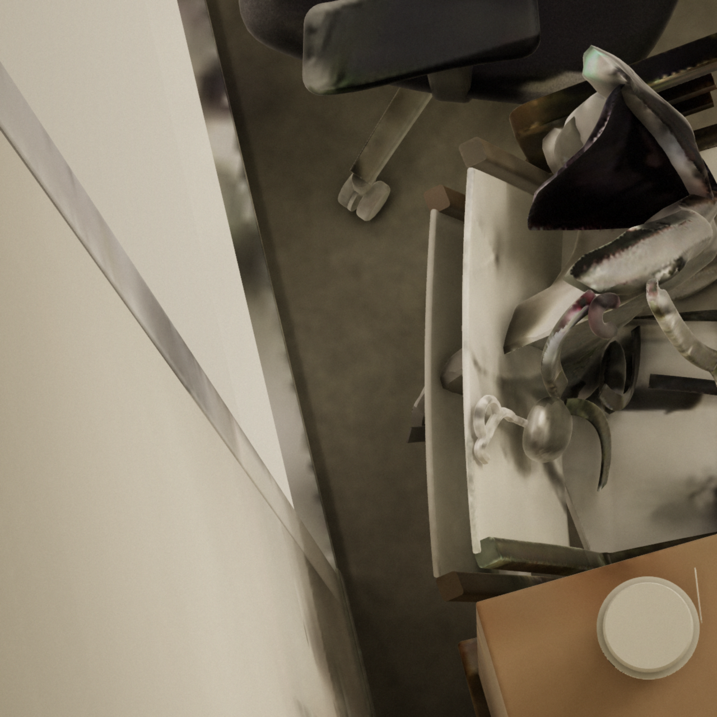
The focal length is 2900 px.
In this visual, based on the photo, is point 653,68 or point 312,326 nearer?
point 653,68

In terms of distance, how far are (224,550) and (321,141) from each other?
5.851 ft

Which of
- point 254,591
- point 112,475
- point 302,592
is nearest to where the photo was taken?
point 112,475

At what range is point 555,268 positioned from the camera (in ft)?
10.254

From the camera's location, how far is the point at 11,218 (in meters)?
1.411

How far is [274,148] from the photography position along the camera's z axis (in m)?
3.873

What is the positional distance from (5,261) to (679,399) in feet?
6.303

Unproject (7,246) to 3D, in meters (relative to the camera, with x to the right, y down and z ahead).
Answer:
(-0.166, -0.053, 1.371)

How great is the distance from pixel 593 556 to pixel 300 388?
785 mm

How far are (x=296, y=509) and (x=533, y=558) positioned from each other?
872 millimetres

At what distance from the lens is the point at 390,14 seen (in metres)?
3.200

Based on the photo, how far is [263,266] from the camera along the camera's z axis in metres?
3.800

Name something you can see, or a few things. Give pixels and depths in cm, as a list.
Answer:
- off-white round disc (662, 618): 230.8 cm

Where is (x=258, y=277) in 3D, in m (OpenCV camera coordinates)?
(-0.131, -0.106, 3.797)

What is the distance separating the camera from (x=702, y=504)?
3.169 metres

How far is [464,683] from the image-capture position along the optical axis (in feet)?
12.199

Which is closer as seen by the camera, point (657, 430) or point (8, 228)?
point (8, 228)

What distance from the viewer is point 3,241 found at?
4.471 ft
